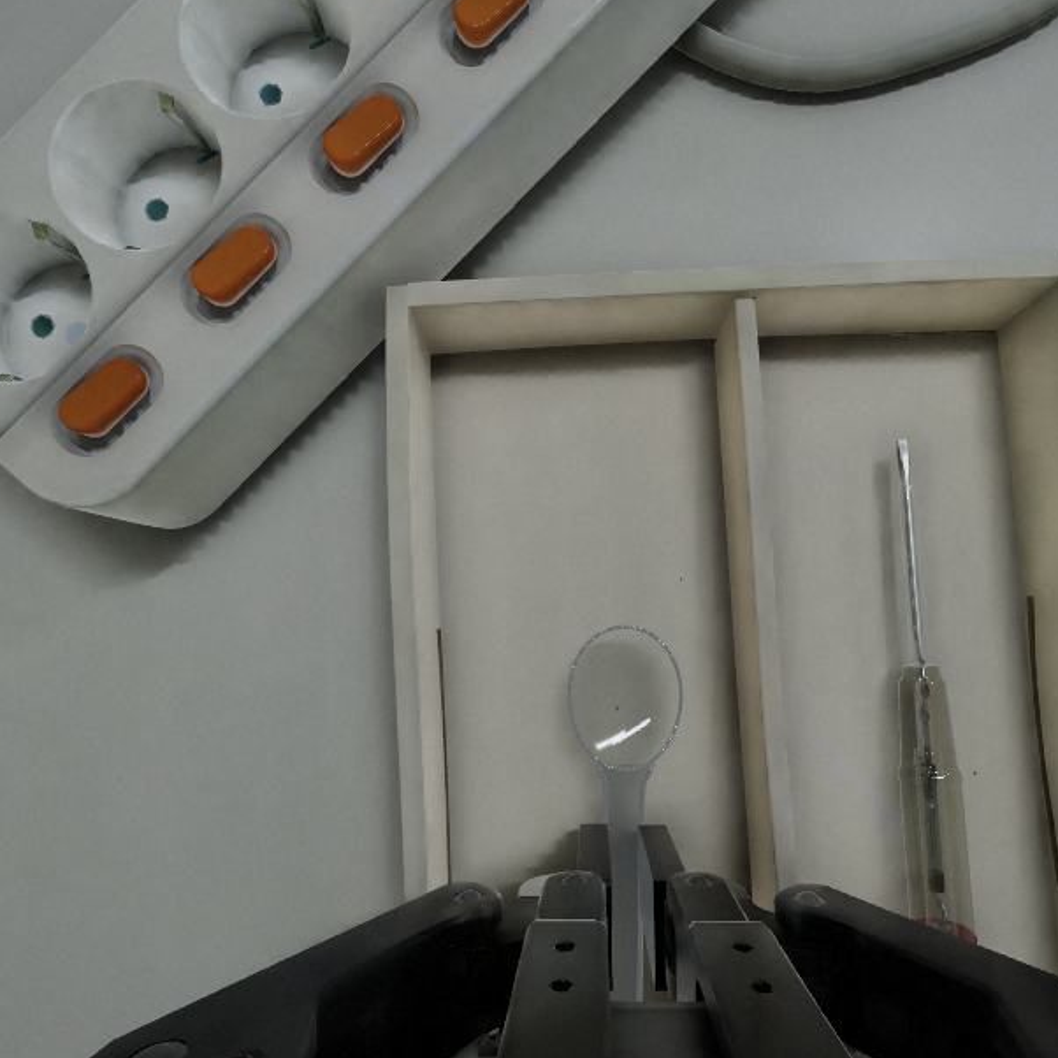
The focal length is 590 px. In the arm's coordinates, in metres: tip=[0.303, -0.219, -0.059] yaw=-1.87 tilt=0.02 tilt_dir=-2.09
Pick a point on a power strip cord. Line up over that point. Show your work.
Power strip cord: pixel (856, 74)
Where the gripper would land: (620, 848)
Offset right in the picture ≈ 0.070 m
Offset up in the picture ≈ 0.222 m
Picture right, in the arm's axes = (cos(yaw), sin(yaw)) = (cos(-1.87), sin(-1.87)) = (-0.295, -0.956)
Picture up, in the arm's axes = (-sin(yaw), cos(yaw)) = (0.956, -0.295)
Move = offset right * picture right + offset up * picture up = 0.070 * (-0.295, -0.956) + 0.222 * (0.956, -0.295) = (0.192, -0.132) m
Target = tip + move = (0.303, -0.219) + (0.192, -0.132) = (0.495, -0.351) m
Distance to move = sqrt(0.192^2 + (-0.132)^2) = 0.233 m
Lined up before moving (within 0.02 m)? 0.233 >= 0.02, so no
